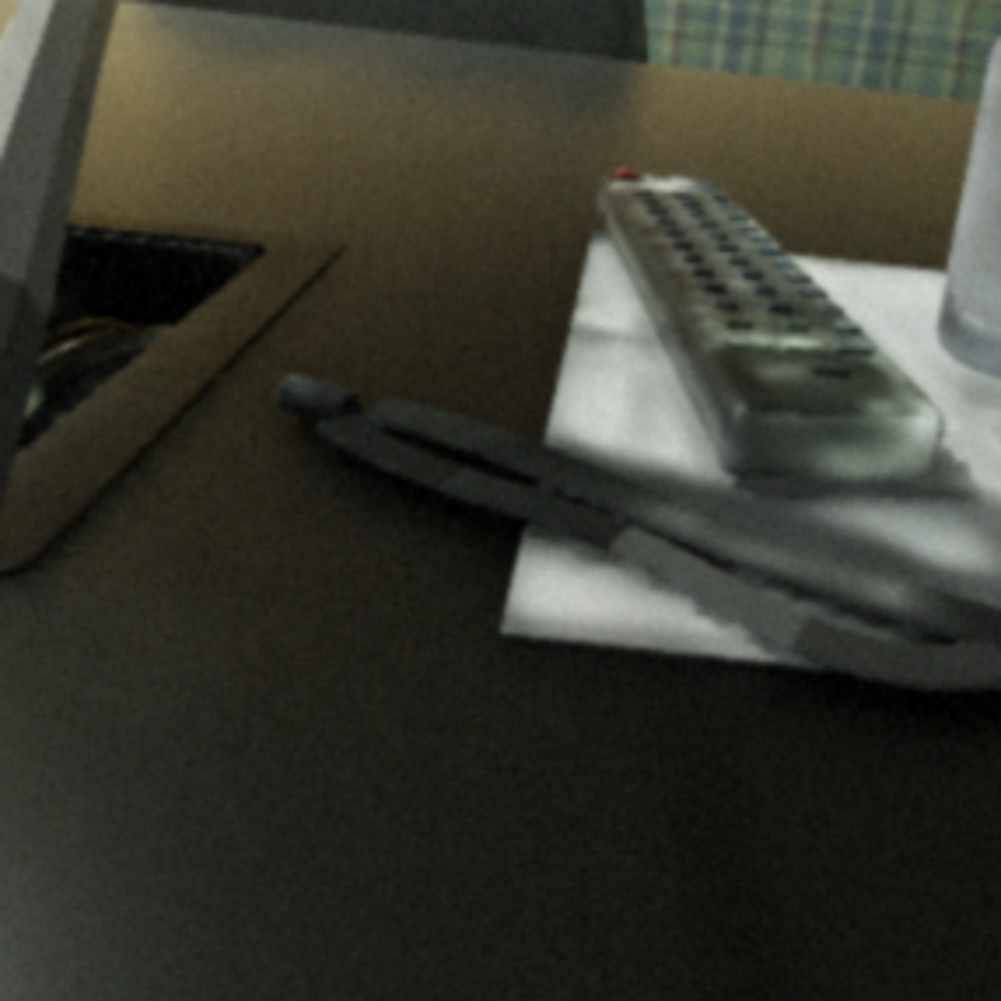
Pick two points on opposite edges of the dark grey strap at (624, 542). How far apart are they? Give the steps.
Physical size ≈ 13.6 cm
Endpoints: (280, 405), (993, 689)
Size in the image = sqrt((993 - 280)^2 + (689 - 405)^2) = 767 px
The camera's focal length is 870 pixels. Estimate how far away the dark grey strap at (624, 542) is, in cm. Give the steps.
Distance from the camera = focal length * physical size / size in the image = 870 * 13.6 / 767 = 15.4 cm
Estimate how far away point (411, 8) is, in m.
0.77
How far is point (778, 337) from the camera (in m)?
0.19
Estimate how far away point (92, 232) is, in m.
0.26
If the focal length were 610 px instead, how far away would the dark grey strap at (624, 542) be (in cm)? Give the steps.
Distance from the camera = focal length * physical size / size in the image = 610 * 13.6 / 767 = 10.8 cm
